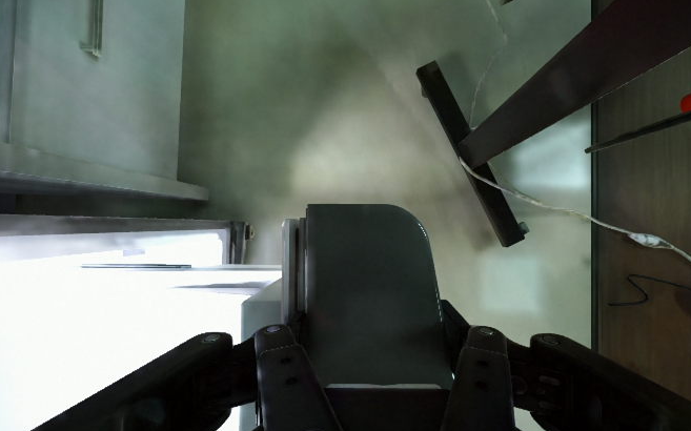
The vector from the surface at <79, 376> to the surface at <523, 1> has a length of 1.478 m.
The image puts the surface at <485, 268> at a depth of 0.792 m.
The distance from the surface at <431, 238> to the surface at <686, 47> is 0.644 m.
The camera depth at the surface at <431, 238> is 0.812 m.
